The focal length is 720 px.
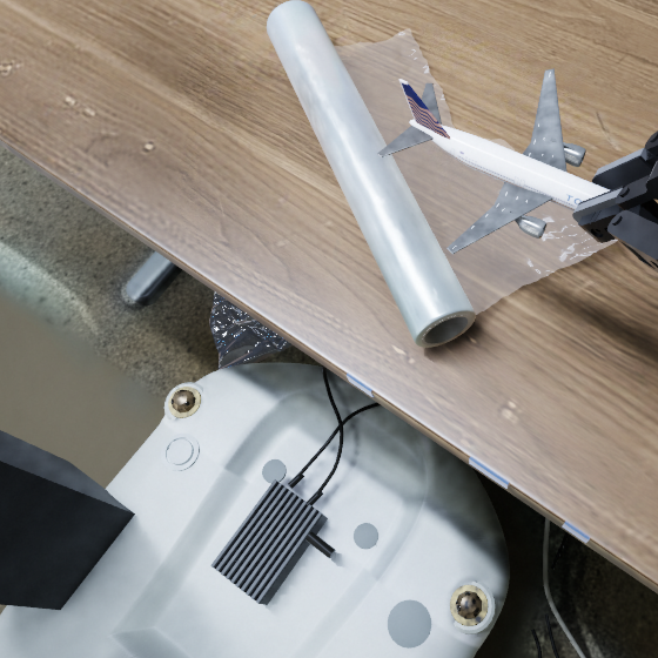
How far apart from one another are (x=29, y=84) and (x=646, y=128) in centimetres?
51.6

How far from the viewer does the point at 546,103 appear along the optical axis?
374mm

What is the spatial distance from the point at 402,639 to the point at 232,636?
0.727ft

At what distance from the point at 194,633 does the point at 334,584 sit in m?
0.185

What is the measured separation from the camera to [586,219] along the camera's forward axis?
33.2 centimetres

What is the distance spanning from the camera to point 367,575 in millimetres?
930

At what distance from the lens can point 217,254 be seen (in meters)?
0.543

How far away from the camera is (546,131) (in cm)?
36.9

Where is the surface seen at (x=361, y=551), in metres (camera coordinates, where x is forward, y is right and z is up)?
(0.952, 0.047, -0.291)

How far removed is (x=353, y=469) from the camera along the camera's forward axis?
998mm

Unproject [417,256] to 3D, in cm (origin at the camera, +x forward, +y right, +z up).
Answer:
(46.1, 5.9, 4.7)

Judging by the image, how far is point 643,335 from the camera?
0.455 meters

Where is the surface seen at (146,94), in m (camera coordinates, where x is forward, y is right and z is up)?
(0.622, -0.149, 0.197)

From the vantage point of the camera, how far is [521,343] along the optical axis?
469 mm

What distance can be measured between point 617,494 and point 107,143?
1.543ft

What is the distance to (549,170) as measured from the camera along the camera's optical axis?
35.0cm
